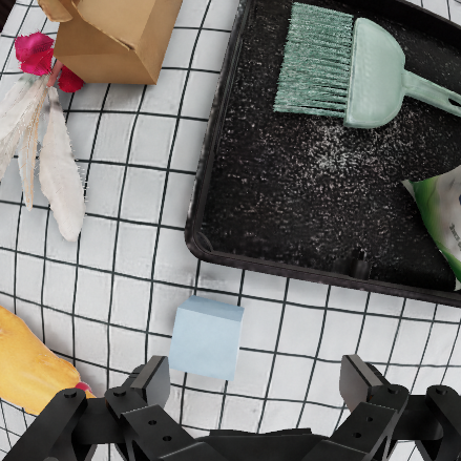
remaining TCP advance to the white feather shuttlecock at x=22, y=121	6.1 cm.
horizontal and vertical TCP correction for the white feather shuttlecock at x=22, y=121	19.0 cm left and 16.4 cm up.
point x=349, y=247 along-axis distance ahead of gripper	11.1 cm.
hand lateral shift for the green hand brush at x=372, y=90	10.4 cm right.
the light blue cube at x=212, y=320 ahead of fingertips along the tool axis	6.7 cm.
fingertip plane to the orange rubber chicken at x=38, y=371	7.0 cm.
